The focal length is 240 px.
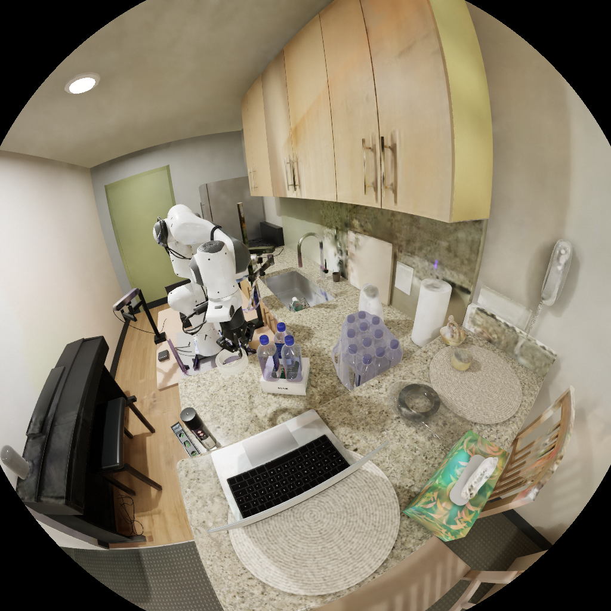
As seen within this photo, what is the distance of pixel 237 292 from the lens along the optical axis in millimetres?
597

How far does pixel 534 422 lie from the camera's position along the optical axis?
1.686 ft

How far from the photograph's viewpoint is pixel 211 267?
20.72 inches

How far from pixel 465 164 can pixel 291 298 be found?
158.0cm

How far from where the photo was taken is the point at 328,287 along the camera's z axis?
5.075 ft

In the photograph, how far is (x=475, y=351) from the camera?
2.415 feet

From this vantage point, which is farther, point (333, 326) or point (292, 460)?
point (333, 326)

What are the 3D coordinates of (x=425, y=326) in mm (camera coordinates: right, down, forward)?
(509, 90, 921)

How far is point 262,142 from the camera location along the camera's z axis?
1475mm

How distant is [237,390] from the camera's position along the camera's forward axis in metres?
0.856

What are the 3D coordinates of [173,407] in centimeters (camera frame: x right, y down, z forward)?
(-115.5, 89.4, 172.1)

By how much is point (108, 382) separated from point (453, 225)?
268.4 centimetres

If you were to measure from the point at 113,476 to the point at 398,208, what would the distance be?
2.449 m

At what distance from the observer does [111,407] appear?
46.08 inches

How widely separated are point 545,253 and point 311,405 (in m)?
0.993

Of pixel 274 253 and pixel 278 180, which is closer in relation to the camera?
pixel 278 180

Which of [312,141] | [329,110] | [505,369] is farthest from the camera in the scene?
[312,141]
